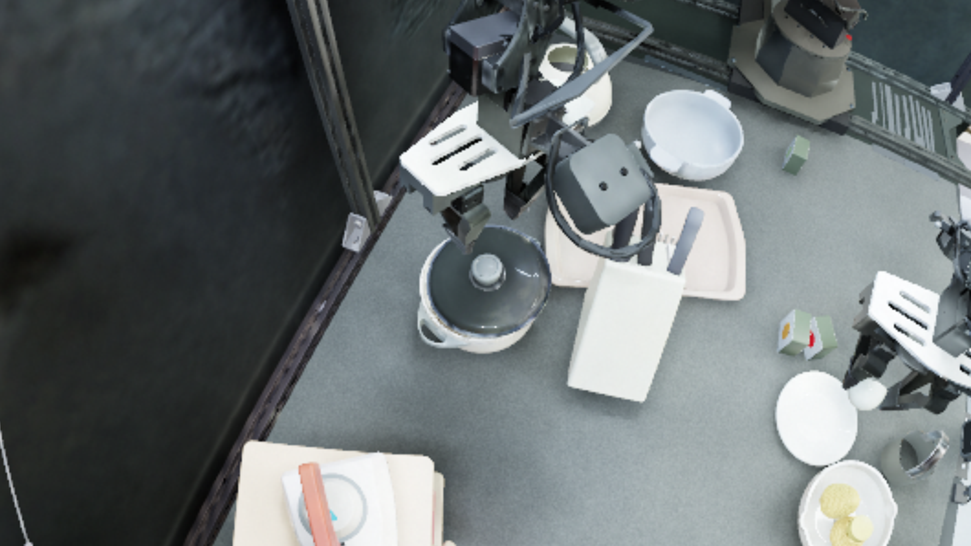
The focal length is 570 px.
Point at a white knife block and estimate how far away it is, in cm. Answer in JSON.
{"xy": [616, 334], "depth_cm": 47.9}
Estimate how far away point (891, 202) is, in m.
0.67
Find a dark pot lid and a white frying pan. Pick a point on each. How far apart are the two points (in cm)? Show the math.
Dark pot lid: at (502, 295), depth ≈ 50.4 cm
White frying pan: at (854, 473), depth ≈ 46.6 cm
Gap in the image plane ≈ 40.1 cm
Depth gap = 50.4 - 46.6 = 3.8 cm
Total distance = √(gap in the image plane² + depth gap²) = √(40.1² + 3.8²) = 40.3 cm
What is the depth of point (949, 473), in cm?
46.8
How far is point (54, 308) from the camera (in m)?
0.25
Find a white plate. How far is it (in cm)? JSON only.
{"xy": [814, 429], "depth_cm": 50.5}
